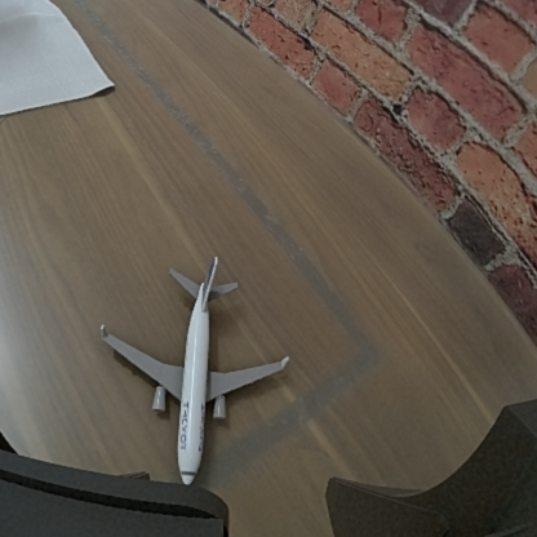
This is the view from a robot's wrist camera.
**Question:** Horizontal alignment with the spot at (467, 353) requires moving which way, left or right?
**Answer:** Compared with the jaws, the spot at (467, 353) is off to the right.

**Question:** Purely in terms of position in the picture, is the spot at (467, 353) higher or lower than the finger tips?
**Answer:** The spot at (467, 353) is higher in the picture.

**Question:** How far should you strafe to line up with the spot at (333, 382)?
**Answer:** The horizontal offset in the image from the tool tip to the spot at (333, 382) is 2.8 inches to the right.

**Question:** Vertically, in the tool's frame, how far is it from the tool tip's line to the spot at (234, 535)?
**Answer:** The up/down move of the end effector in its own frame that lines it up with the spot at (234, 535) is 3.7 inches down.

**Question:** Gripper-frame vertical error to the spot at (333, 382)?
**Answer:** The TCP, moving up or down in the gripper's frame to center on the spot at (333, 382), needs to go 1.8 inches down.

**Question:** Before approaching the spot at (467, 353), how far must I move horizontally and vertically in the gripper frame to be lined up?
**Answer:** The sideways and vertical offset from the gripper's axis to the spot at (467, 353) is 9.4 inches to the right and 2.7 inches down.

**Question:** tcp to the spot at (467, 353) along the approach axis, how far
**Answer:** In the gripper's forward direction, the gap from the tips to the spot at (467, 353) measures 8.3 inches.

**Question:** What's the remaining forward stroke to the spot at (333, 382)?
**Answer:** Along the tool axis, the spot at (333, 382) sits beyond the tool tip by 5.7 inches.

